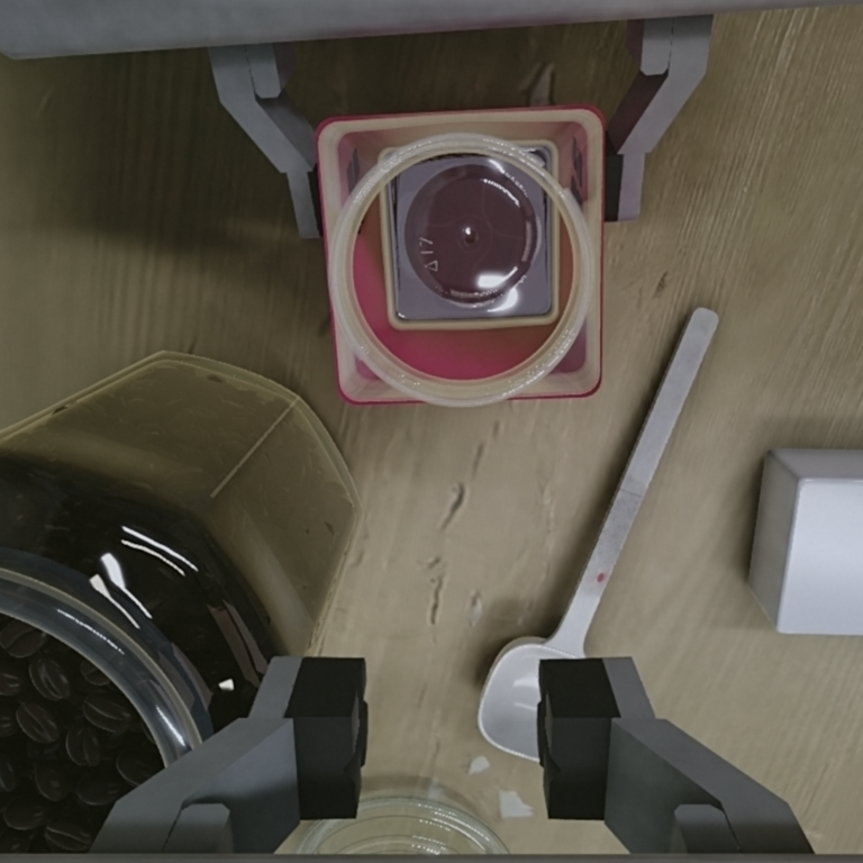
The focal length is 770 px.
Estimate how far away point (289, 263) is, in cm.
25.5
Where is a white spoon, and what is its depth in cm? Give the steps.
Pixel: (517, 697)
Edges: (499, 748), (706, 309)
Span in pixels = sqrt((706 - 499)**2 + (748 - 309)**2) = 485 px
Actual span ~ 17.5 cm
Distance = focal length * actual span / span in pixels = 770 * 17.5 / 485 = 27.8 cm
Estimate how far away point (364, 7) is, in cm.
14.9
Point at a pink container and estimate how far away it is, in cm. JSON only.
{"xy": [424, 292], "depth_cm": 25.4}
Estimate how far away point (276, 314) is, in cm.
26.0
